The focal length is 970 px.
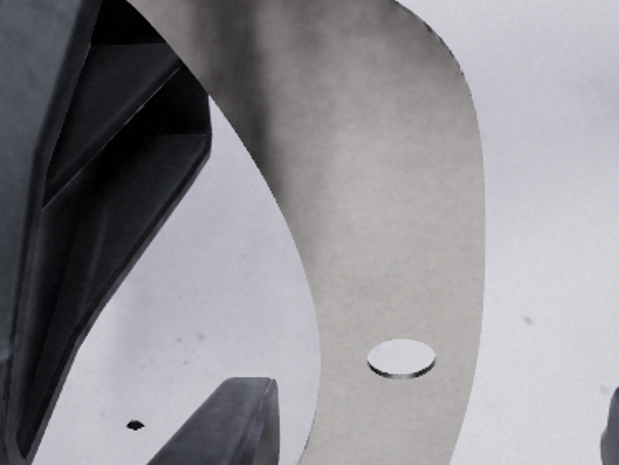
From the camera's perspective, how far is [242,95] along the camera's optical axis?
8.7 centimetres

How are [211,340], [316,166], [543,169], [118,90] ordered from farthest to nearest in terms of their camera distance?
1. [543,169]
2. [211,340]
3. [118,90]
4. [316,166]

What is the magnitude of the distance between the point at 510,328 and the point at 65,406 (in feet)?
0.605

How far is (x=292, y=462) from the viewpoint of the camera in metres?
0.366

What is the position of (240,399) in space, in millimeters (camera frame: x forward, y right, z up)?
(103, -7, -17)

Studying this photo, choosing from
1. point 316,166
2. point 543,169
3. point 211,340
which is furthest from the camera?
point 543,169

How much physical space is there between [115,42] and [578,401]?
0.275m

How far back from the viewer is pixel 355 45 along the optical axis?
83 millimetres

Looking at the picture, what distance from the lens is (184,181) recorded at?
6.91 inches

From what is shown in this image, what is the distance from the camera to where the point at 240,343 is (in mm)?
407

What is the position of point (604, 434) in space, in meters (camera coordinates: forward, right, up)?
(0.117, 0.035, -0.024)

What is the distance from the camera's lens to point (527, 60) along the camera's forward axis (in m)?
0.565

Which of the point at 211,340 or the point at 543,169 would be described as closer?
the point at 211,340

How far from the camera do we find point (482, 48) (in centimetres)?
57.4

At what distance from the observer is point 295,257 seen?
17.49 inches

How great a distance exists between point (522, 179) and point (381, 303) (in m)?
0.390

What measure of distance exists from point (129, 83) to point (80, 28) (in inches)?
1.24

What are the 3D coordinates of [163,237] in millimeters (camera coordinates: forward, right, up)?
(454, -68, -2)

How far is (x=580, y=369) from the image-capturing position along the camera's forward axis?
39.6cm

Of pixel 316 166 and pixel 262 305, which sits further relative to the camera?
pixel 262 305

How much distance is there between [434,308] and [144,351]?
1.012 ft

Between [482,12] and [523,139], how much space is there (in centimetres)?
13.3
